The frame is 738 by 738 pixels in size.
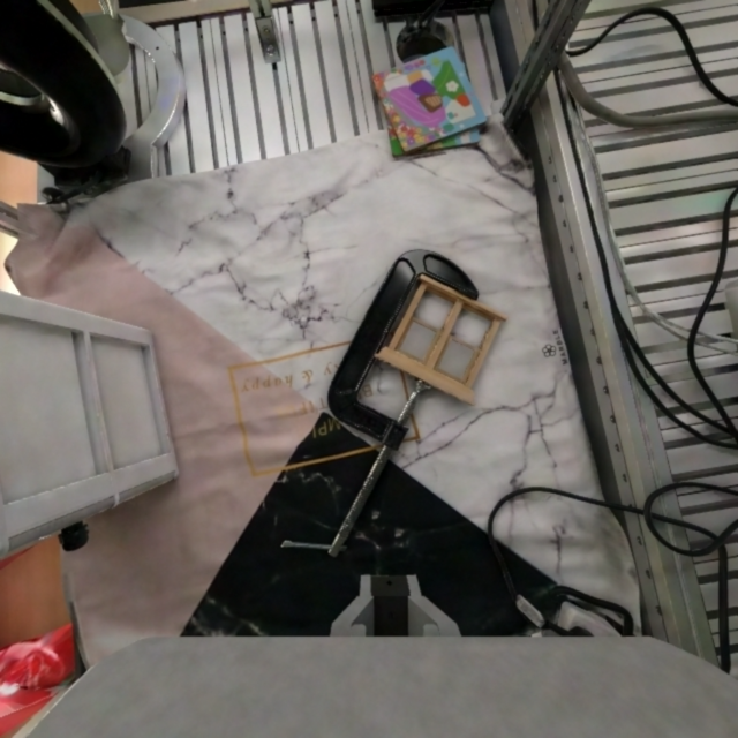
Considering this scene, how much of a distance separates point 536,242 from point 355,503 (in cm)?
48.7

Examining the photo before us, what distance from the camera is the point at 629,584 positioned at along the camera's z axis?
1.207ft

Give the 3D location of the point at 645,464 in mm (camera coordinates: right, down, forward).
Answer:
(342, 118, 335)

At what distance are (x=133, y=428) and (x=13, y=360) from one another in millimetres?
141

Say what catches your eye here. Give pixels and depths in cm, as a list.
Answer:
- wooden window [447,367]: 40.8 cm
- thin black cable [730,428]: 32.3 cm
- power cable [495,511]: 39.7 cm
- colourful puzzle board [437,111]: 43.8 cm

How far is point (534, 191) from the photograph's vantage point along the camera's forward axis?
0.43 metres

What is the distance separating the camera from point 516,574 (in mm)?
394

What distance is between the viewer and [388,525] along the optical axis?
0.40 metres

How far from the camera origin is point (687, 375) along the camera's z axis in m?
0.35

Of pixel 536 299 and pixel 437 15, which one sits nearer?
pixel 536 299

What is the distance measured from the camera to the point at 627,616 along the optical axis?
363mm

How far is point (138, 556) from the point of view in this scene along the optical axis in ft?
1.32

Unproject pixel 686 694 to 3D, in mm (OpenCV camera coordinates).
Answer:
(90, 93, 77)

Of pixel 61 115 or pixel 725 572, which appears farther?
pixel 61 115

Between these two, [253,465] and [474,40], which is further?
[474,40]

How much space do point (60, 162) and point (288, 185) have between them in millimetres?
327

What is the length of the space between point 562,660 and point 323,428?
1.148ft

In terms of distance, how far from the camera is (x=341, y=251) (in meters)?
0.43
